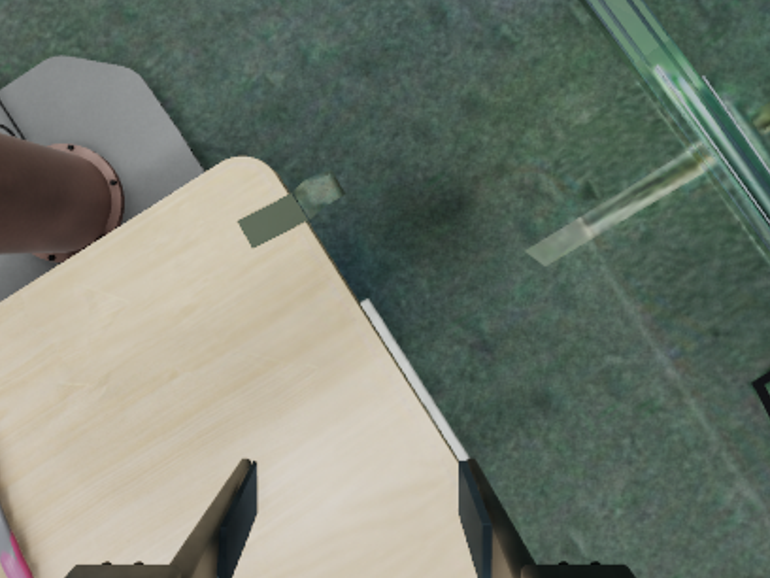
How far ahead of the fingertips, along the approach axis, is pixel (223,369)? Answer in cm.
The forward distance from the fingertips along the approach axis to pixel (223,369) is 14.3 cm.
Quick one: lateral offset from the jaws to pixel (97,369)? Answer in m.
To line the gripper up with pixel (97,369), it needs to move 0.181 m to the left.
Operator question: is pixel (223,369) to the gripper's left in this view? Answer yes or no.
yes
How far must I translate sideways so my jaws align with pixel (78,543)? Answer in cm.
The left/right gap between the gripper fingers and pixel (78,543) measures 19.2 cm to the left.
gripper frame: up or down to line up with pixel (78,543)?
To aim directly at pixel (78,543), the end effector must shift, in its own frame, down.
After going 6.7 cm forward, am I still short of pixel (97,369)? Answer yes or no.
yes
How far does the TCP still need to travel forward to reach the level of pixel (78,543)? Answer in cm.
Moving straight along its axis, the tool tip reaches the level of pixel (78,543) after 14.0 cm.
